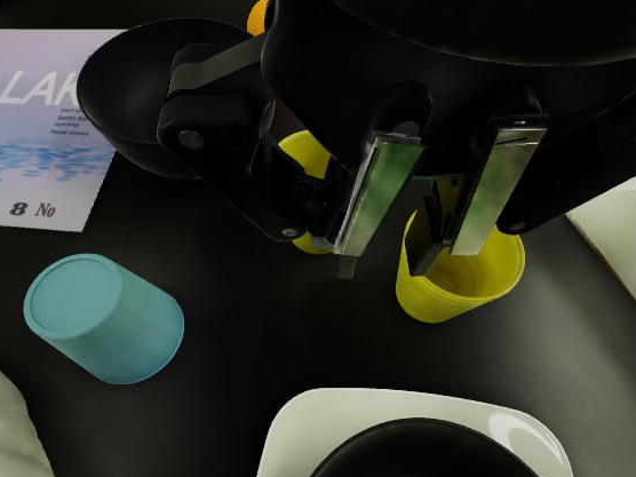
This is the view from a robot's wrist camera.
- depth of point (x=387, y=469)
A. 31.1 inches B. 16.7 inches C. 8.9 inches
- C
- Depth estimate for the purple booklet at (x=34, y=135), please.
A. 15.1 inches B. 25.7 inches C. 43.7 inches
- A
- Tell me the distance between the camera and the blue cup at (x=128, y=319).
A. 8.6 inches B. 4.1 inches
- A
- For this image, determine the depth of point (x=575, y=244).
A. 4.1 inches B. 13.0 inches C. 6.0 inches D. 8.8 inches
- B
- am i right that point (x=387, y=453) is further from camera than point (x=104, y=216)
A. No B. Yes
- A
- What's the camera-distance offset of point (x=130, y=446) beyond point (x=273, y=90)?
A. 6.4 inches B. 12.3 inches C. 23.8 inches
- A
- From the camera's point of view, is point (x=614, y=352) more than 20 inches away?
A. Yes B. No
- B
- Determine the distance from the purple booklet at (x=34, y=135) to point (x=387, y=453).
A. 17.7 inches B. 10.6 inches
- A
